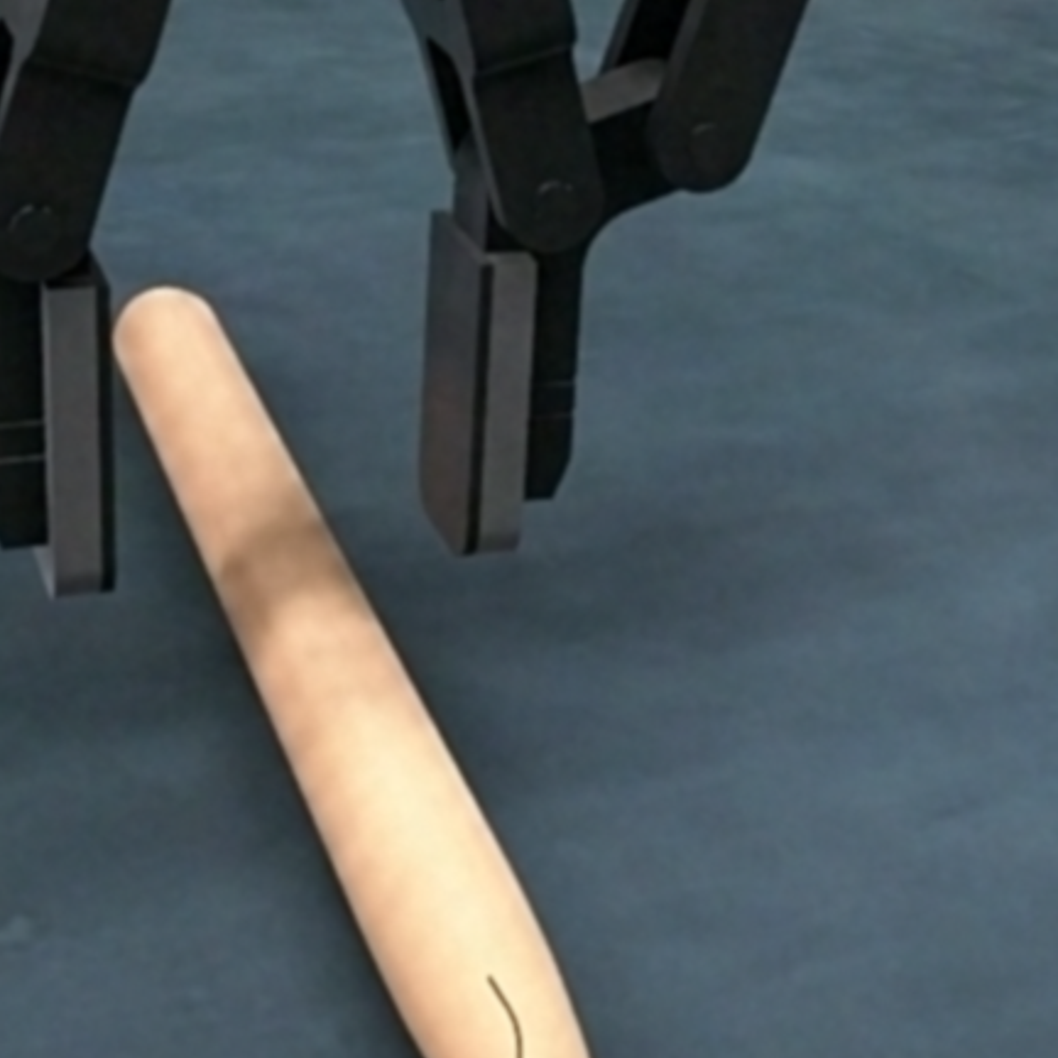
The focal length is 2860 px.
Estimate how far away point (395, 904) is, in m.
0.278
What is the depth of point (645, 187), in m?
0.335
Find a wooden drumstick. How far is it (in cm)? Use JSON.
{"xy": [412, 855], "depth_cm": 28.3}
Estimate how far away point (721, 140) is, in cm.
33.0
